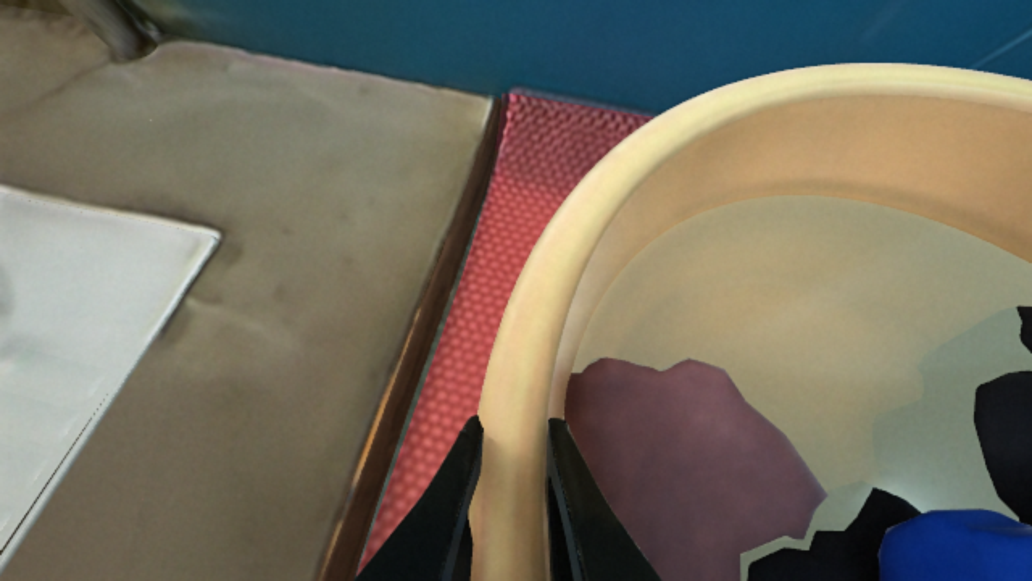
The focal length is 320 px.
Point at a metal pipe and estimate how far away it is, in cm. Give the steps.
Location: (99, 12)
Opposite edges: (96, 36), (123, 6)
Size in the image = √((123 - 96)² + (36 - 6)²) = 40 px
Physical size ≈ 3.4 cm
Depth = focal length × physical size / size in the image = 320 × 3.4 / 40 = 27.2 cm
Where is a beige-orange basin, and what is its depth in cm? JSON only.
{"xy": [879, 246], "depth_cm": 18.3}
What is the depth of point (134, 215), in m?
0.231
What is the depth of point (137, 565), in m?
0.160
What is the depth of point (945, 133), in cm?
16.3
